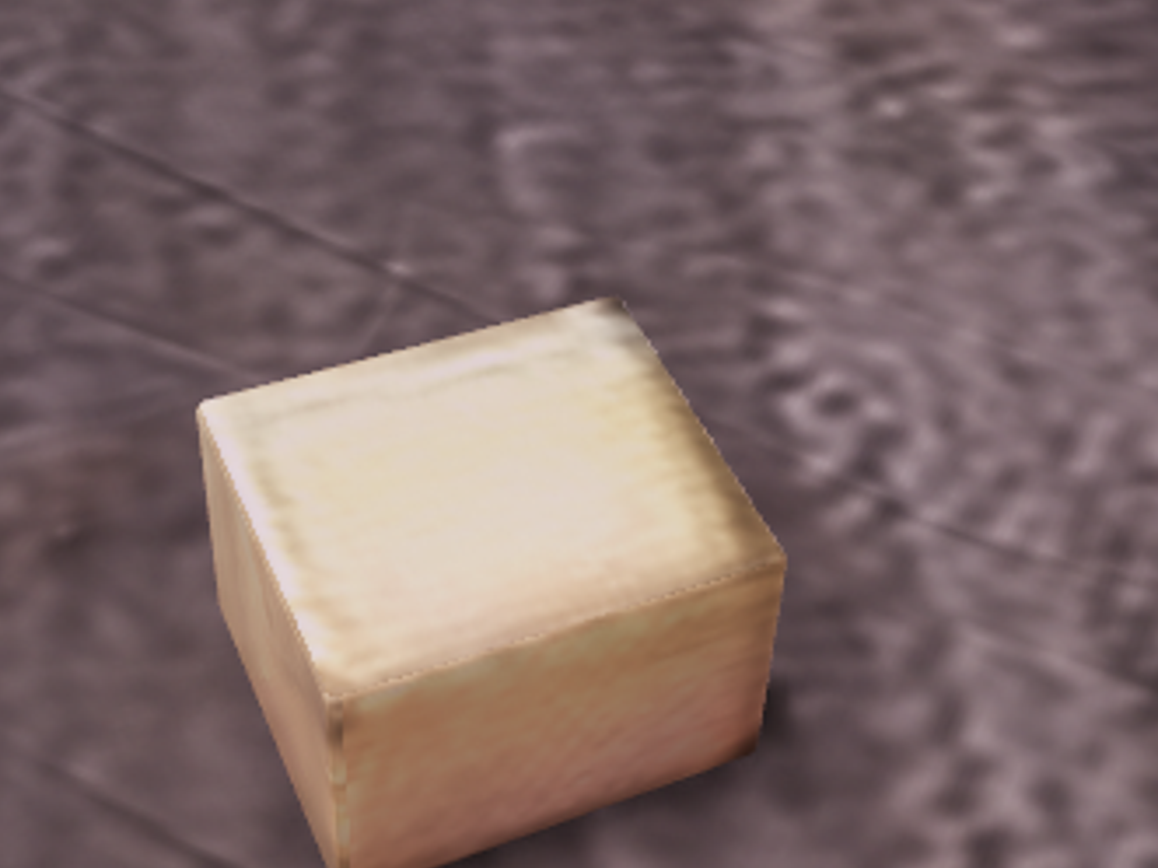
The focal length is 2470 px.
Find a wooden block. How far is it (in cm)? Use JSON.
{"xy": [376, 589], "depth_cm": 28.6}
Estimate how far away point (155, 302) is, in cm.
37.6
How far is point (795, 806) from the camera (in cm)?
32.0
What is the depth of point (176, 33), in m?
0.419
